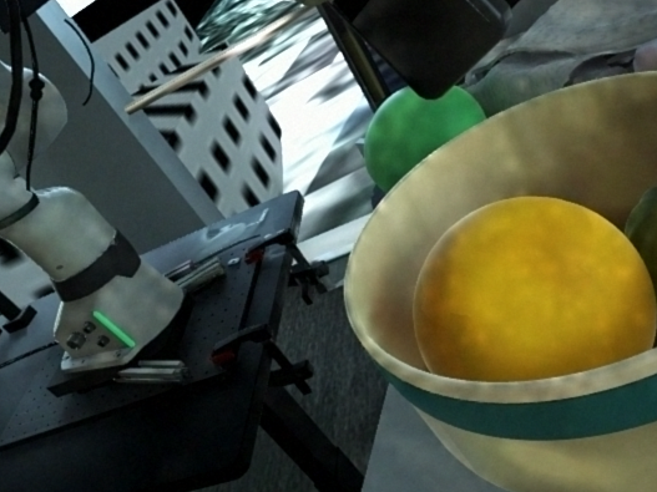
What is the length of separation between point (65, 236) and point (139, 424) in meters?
0.277

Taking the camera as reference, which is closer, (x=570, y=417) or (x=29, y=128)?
(x=570, y=417)

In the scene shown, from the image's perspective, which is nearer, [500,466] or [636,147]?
[500,466]

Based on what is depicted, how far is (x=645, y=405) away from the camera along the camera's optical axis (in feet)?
0.412

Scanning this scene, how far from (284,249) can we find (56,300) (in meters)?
0.624

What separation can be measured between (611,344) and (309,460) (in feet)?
3.512

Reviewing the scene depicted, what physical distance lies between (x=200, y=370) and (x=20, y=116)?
0.398 metres

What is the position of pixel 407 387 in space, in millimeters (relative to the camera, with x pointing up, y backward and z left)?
(-35, -156, -19)

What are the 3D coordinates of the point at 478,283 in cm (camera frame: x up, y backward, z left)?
(-0.9, -15.5, -3.7)

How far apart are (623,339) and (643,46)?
0.164 metres

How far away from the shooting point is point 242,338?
85.9cm

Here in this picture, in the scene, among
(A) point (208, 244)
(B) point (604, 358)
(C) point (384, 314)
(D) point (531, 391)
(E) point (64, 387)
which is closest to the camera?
(D) point (531, 391)

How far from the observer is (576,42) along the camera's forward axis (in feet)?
1.022

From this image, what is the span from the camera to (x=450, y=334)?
160 millimetres

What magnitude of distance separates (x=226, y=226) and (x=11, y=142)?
1.585 feet

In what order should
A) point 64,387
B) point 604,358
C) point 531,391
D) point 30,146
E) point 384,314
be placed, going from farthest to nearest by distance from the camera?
1. point 64,387
2. point 30,146
3. point 384,314
4. point 604,358
5. point 531,391

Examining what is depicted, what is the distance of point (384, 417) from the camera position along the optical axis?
26.1 cm

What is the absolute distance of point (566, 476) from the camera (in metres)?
0.148

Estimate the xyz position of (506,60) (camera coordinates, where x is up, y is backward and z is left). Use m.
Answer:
(0.098, -0.342, -0.095)

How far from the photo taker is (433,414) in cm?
15.6

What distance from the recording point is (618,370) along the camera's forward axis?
12.1 cm

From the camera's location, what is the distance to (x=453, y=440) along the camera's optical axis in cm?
16.6

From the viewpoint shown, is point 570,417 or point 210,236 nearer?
point 570,417
